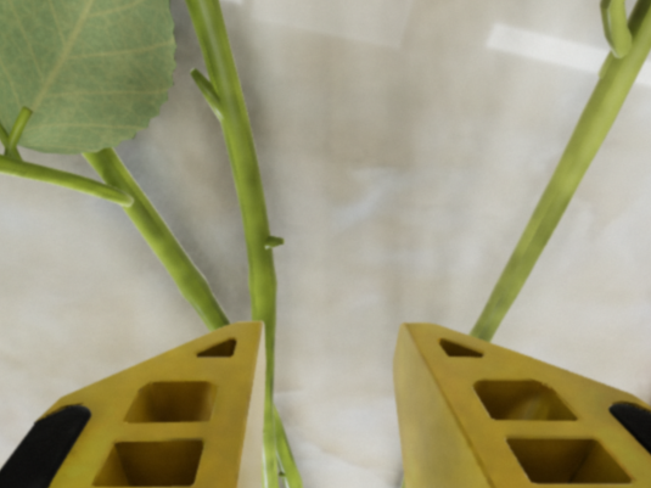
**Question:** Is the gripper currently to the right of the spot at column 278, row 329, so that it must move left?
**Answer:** yes

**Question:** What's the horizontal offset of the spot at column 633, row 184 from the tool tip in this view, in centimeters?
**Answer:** Maybe 6.7 centimeters to the right.

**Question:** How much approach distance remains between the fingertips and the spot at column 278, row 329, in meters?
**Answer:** 0.031 meters in the pointing direction.

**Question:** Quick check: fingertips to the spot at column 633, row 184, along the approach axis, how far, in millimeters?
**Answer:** 38 millimeters forward.

